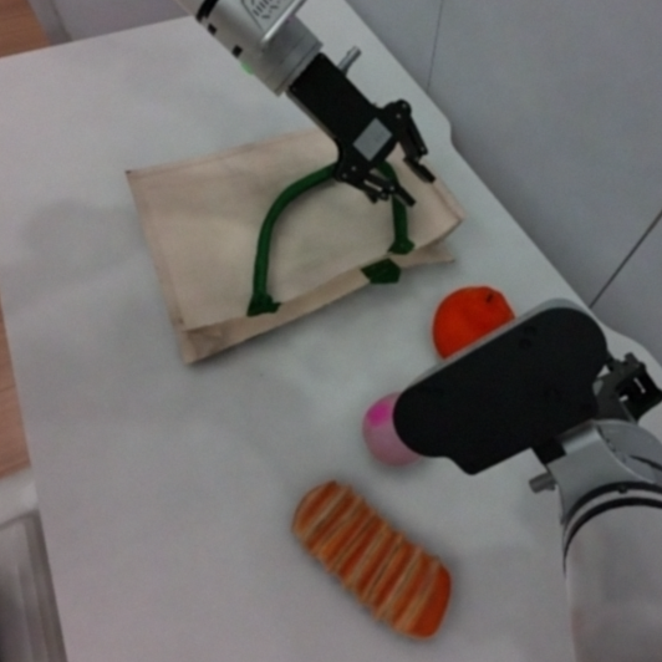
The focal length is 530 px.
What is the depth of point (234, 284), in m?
0.527
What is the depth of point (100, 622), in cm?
41.5
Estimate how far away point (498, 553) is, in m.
0.457
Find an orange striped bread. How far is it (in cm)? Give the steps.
Location: (405, 596)
Endpoints: (300, 501), (444, 618)
Span in the image = √((444 - 300)² + (618 - 501)²) = 186 px
Actual span ≈ 14.1 cm
Distance = focal length · actual span / span in the image = 530 · 14.1 / 186 = 40.2 cm
